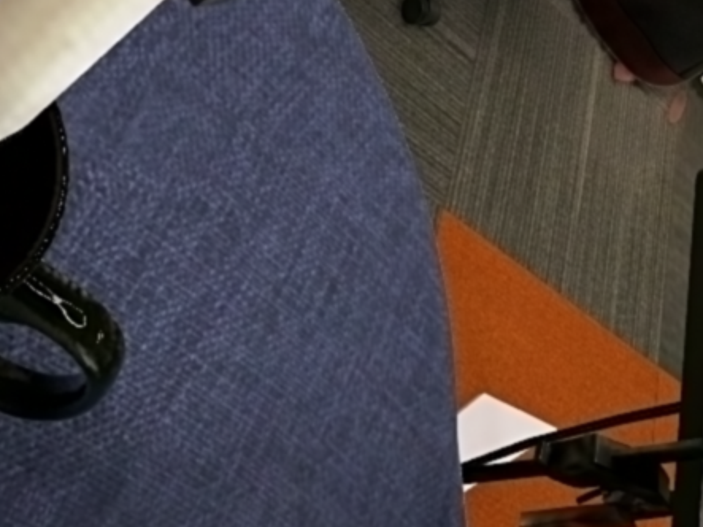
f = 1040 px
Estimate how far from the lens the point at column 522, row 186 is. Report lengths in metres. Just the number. 1.89
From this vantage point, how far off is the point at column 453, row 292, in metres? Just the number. 1.69
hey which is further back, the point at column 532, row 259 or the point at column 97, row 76 point at column 532, row 259
